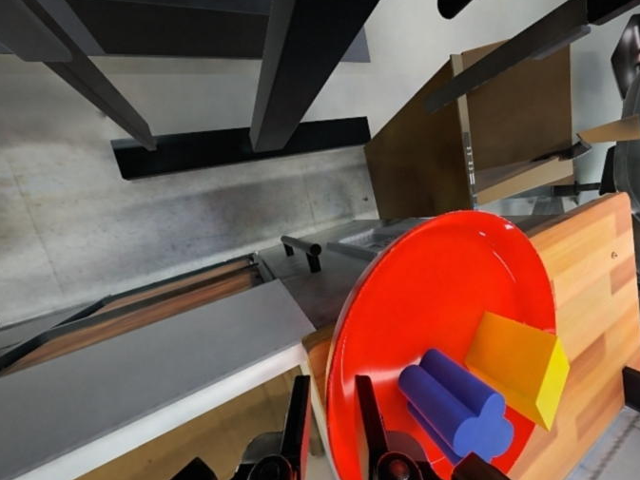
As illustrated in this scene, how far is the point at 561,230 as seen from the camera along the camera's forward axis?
19.7 cm

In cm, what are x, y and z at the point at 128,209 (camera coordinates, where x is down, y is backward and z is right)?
(-7.6, -56.0, -45.0)

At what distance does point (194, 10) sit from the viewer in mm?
448

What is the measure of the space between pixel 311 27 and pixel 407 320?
275mm

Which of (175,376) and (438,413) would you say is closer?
(438,413)

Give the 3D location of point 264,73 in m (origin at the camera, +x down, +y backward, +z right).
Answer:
(-0.243, -0.323, -0.078)

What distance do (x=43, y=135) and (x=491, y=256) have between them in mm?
820

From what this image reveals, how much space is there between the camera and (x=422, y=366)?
14.0cm

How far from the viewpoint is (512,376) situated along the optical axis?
132mm

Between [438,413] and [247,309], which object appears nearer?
[438,413]

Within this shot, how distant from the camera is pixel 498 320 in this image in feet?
0.497

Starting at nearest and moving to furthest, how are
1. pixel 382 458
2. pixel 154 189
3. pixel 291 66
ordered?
1. pixel 382 458
2. pixel 291 66
3. pixel 154 189

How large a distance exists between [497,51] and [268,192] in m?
0.576

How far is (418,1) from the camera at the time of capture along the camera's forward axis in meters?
0.790

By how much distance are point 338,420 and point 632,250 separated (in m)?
0.387

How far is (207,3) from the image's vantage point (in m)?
0.448

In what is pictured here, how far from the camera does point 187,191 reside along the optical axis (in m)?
0.597
